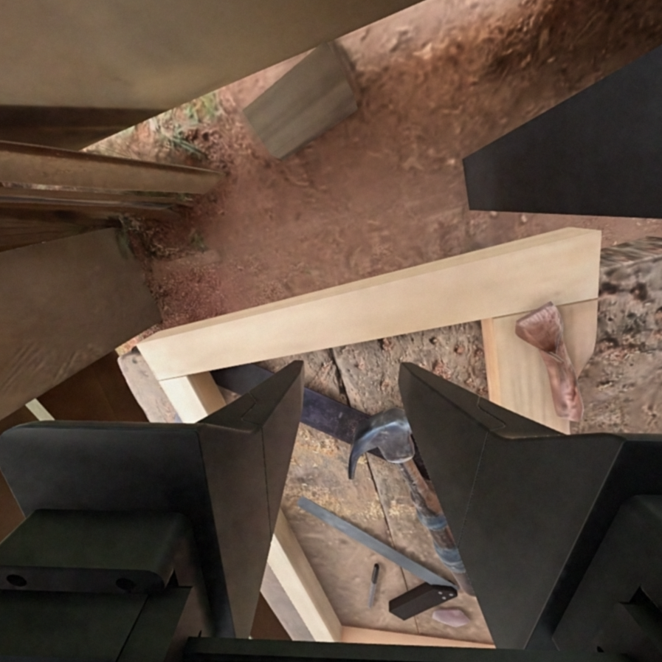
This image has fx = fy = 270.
When you look at this picture and think about how far things are from the camera, which would you say is nearer, the brown wooden block @ [306, 117] or the try square @ [420, 595]?

the try square

How far back from the lens is the dark flat metal strip @ [325, 421]? Round it.

31 centimetres

Estimate how far the dark flat metal strip @ [325, 421] lies from the spot at [361, 297] in the physical scene. Round it.

17 centimetres

How far is the spot at [572, 237] from me, looking through this camera? Round it.

17 centimetres

I want the one farther from the camera, the reddish-brown bark chip @ [549, 336] or the spot at [584, 190].

the spot at [584, 190]

What is the distance between the camera and the spot at [177, 584]? Round it.

4 centimetres

Calculate the distance from the brown wooden block @ [306, 117] to the try square @ [420, 595]. Round it.

99 centimetres

Given the spot at [322, 66] and the spot at [298, 550], return the one farther from the camera.

the spot at [322, 66]

